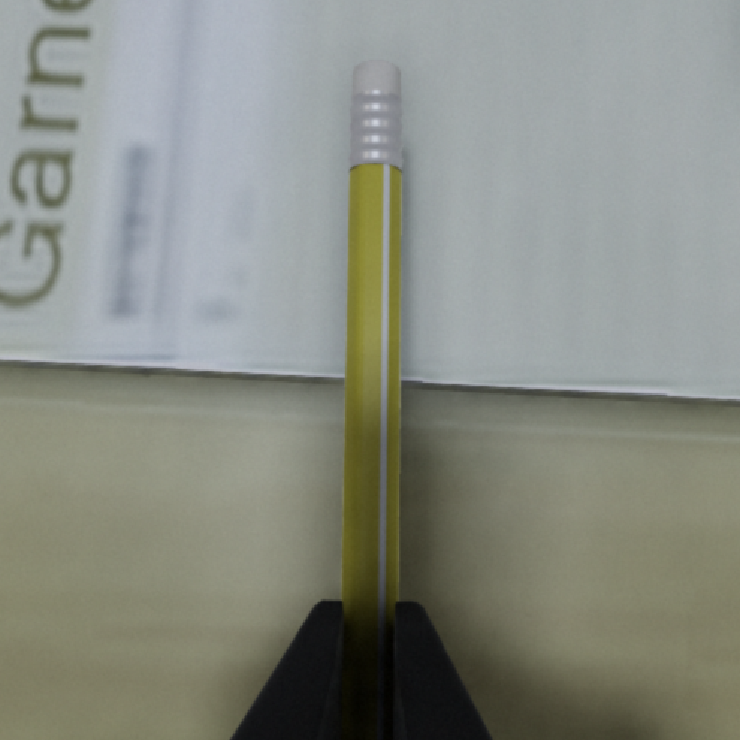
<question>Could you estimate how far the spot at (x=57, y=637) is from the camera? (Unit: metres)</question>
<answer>Its depth is about 0.157 m.</answer>
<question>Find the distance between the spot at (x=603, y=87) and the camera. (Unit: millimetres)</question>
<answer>Its depth is about 150 mm.</answer>
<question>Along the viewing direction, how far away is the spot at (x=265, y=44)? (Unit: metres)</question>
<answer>It's 0.153 m away.</answer>
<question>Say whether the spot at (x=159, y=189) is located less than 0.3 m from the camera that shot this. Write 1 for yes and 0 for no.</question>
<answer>1</answer>
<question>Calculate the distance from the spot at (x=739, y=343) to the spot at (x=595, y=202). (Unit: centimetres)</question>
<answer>It comes to 3.4 cm.</answer>
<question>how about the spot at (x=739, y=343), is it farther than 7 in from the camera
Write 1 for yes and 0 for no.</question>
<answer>0</answer>
